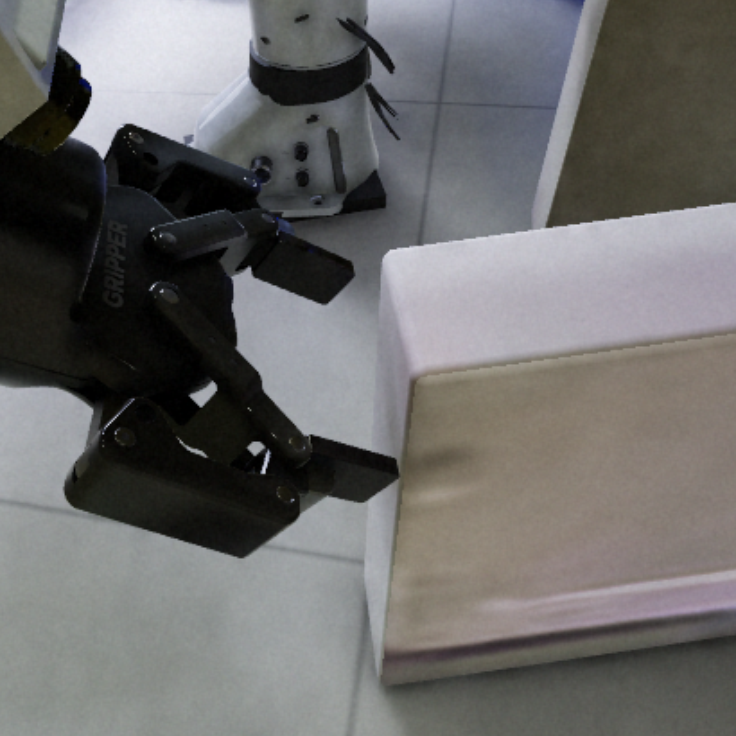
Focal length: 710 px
1. So how far away from us is the surface at column 528, row 275 in this picture? (Unit: centimetres)
25.8
2. Depth-wise, which is further back, the surface at column 135, row 200 or the surface at column 415, row 663?
surface at column 415, row 663
3. Quick one: depth of the surface at column 604, row 429? (Unit: centimetres)
26.6
4. Distance of the surface at column 135, row 200 relative to the surface at column 101, row 275? (Unit: centimetres)
4.0
